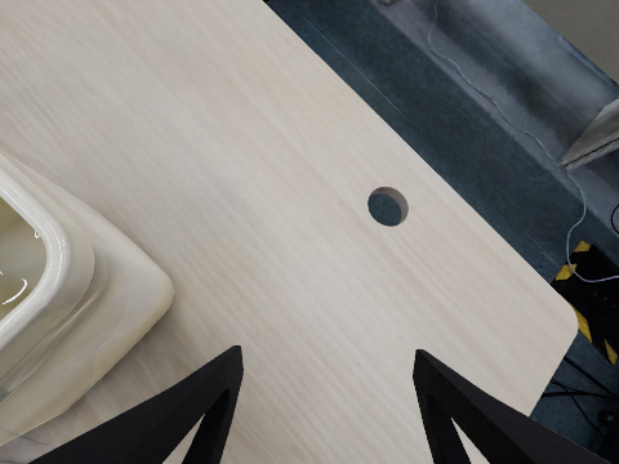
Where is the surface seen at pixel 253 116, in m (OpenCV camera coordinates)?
(-0.065, -0.137, 0.321)

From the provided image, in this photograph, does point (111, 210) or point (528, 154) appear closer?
point (111, 210)

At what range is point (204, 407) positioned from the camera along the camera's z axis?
0.250ft

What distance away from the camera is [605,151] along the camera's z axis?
1.01 metres

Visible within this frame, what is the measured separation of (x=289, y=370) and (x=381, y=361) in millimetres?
89

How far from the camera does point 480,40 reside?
1.34m

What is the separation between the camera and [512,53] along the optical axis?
1.34 meters

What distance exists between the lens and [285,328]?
0.26 meters

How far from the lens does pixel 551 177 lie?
1.13 metres

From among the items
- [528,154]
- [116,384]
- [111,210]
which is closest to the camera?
[116,384]

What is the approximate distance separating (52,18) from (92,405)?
42.0 cm

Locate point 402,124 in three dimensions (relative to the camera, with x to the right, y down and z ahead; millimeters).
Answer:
(400, -458, 1118)

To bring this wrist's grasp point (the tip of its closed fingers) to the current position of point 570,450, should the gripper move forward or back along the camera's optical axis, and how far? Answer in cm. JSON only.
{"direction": "back", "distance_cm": 5.8}

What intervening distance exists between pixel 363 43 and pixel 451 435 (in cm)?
149.3

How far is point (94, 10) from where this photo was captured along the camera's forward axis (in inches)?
13.29

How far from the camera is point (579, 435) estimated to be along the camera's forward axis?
838 mm

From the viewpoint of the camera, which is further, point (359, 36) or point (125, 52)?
point (359, 36)

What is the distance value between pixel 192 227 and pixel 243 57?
0.23 m

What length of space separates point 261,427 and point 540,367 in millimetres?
292

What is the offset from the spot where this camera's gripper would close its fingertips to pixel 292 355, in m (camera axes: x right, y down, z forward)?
(-0.023, 0.065, 0.146)

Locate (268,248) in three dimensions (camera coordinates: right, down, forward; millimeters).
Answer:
(-41, 16, 278)

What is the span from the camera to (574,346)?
0.92m

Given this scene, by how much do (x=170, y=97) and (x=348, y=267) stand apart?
280mm

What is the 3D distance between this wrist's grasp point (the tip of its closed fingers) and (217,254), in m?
0.19

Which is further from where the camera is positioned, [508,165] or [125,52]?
[508,165]

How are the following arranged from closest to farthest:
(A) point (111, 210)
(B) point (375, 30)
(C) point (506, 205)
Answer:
(A) point (111, 210) → (C) point (506, 205) → (B) point (375, 30)

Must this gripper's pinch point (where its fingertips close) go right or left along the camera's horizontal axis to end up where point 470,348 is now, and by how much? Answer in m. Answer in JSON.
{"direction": "right", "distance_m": 0.161}
